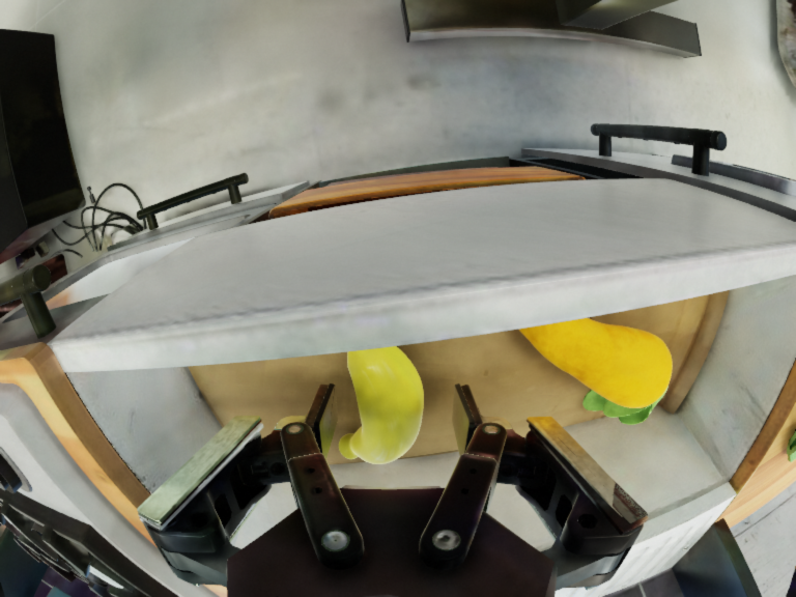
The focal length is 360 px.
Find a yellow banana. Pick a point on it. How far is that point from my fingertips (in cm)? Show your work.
Where the fingertips would meet: pixel (394, 397), depth ~ 17.2 cm
Yellow banana: pixel (376, 442), depth ~ 15.7 cm
Ahead = object depth - fingertip depth = 15.7 - 17.2 = -1.5 cm
Right of the fingertips ~ -0.8 cm
Down from the fingertips ~ 1.8 cm
Straight-line distance = sqrt(ahead**2 + right**2 + down**2) = sqrt((-1.5)**2 + (-0.8)**2 + 1.8**2) = 2.5 cm
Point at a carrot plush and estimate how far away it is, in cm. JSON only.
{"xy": [604, 365], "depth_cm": 14.3}
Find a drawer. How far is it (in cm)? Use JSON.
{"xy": [167, 227], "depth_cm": 43.2}
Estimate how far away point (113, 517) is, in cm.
11.2
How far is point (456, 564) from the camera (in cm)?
6.6
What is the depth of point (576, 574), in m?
0.066
